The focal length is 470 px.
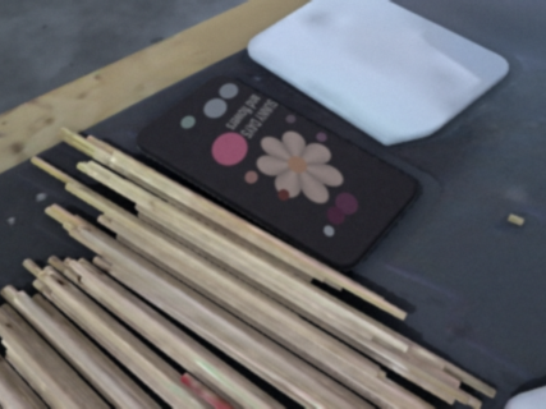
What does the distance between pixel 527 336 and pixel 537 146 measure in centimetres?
13.3

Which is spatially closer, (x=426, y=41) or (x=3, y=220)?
(x=3, y=220)

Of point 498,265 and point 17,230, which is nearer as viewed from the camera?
point 498,265

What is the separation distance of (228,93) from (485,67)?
18.8 centimetres

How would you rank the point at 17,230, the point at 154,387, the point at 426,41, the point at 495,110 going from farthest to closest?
the point at 426,41
the point at 495,110
the point at 17,230
the point at 154,387

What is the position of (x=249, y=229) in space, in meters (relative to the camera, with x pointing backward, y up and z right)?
(-0.268, -0.014, -0.013)

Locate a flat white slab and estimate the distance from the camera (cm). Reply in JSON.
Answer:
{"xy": [357, 59], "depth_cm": 35.3}

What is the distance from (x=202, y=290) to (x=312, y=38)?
8.68 inches

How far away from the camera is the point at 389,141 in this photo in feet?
1.011

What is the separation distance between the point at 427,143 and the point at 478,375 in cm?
14.9

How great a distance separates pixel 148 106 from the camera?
0.345 meters

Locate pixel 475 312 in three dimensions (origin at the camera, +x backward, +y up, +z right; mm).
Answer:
(-247, -57, 107)

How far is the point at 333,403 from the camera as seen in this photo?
0.698 feet

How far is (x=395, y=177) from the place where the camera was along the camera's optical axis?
287 mm

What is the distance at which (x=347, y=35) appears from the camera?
14.54 inches

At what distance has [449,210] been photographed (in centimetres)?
28.3

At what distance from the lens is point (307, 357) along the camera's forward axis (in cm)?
23.4

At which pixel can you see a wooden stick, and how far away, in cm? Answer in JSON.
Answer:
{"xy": [174, 357], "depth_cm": 23.8}

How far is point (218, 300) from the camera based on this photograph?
9.98 inches

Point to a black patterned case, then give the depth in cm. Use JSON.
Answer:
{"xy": [211, 143], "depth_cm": 30.9}
